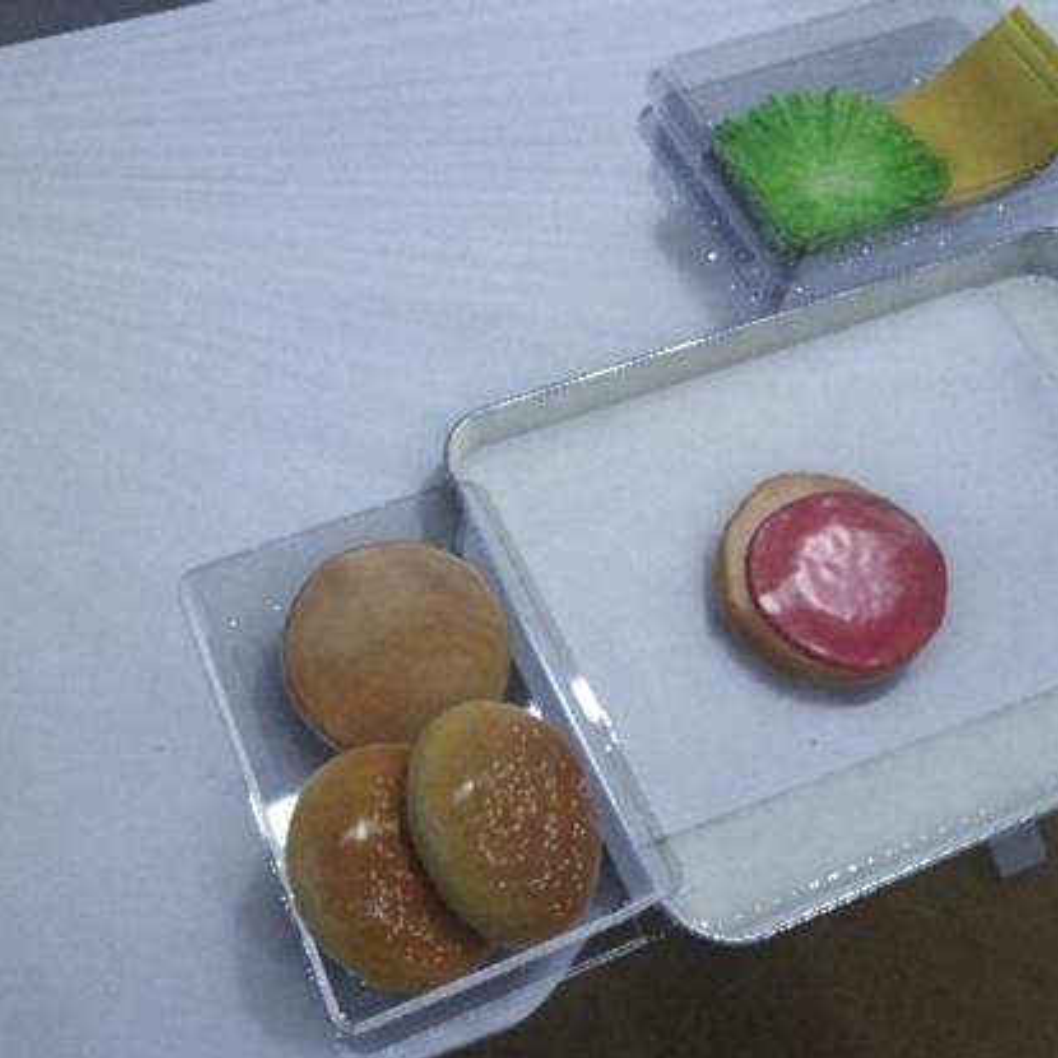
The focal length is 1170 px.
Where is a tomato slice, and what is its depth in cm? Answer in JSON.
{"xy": [868, 605], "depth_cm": 49.8}
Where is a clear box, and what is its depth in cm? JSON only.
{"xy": [681, 179], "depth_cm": 58.9}
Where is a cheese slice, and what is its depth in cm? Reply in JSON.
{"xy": [1056, 85], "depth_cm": 58.6}
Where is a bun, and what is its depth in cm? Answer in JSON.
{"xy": [758, 638], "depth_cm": 50.1}
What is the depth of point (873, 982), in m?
1.244
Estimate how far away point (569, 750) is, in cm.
45.2
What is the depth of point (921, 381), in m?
0.586
